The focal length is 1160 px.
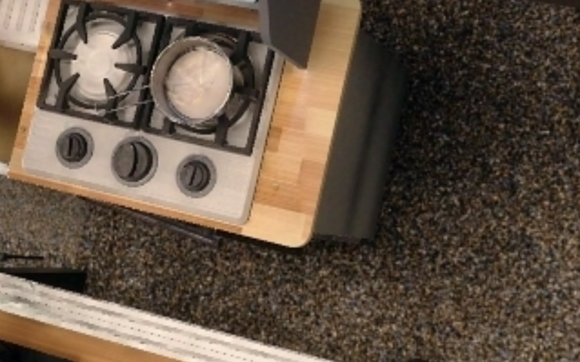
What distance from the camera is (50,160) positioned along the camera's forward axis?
1369 mm

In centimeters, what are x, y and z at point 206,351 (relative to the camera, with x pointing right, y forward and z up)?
(-9.2, 129.0, -18.7)

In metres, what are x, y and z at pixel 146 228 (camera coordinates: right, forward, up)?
(-0.236, 1.914, -0.077)

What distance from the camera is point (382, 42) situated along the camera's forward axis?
1.822 metres

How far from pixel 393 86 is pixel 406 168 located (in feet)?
0.475

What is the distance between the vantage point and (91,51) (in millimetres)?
1356

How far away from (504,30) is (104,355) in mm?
810

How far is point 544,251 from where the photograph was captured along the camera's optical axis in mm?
1732

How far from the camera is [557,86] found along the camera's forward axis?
174.3 centimetres

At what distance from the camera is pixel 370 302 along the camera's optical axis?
1.800 metres

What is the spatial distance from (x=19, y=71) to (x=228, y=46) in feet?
1.132

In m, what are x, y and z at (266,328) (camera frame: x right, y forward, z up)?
(-0.038, 1.844, -0.230)

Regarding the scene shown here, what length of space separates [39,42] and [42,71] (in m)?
0.037

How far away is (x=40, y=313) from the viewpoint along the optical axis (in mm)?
1356

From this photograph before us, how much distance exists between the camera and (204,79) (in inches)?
51.13

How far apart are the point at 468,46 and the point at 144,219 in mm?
642

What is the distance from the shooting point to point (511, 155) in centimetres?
175.5
